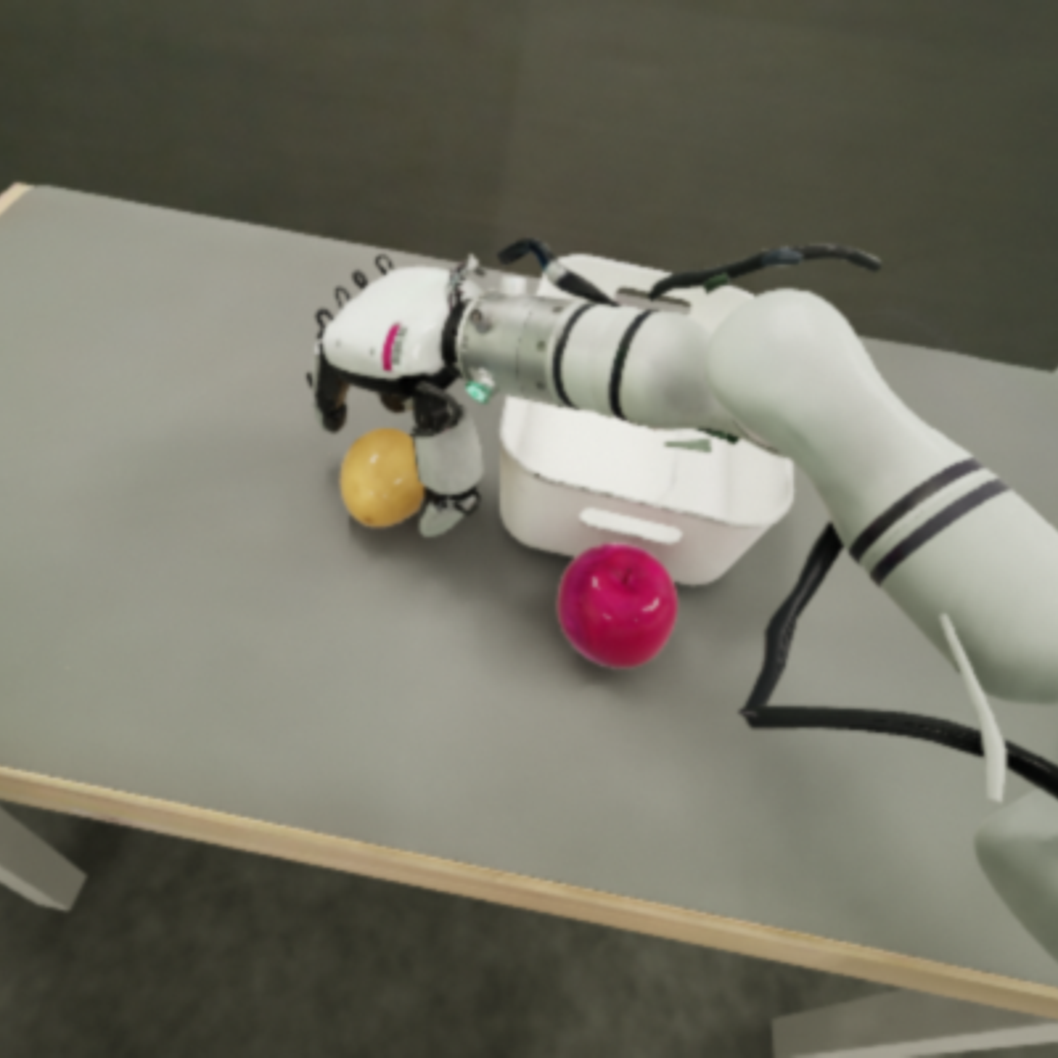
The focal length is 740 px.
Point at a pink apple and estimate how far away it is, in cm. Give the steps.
Location: (604, 622)
Edge pixels: (617, 542), (617, 669)
Span in pixels = 669 - 542 = 127 px
Real span ≈ 8.2 cm
Distance = focal length * real span / span in pixels = 740 * 8.2 / 127 = 47.8 cm
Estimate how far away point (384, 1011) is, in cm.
102.5
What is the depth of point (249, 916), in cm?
108.0
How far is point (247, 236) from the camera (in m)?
0.781
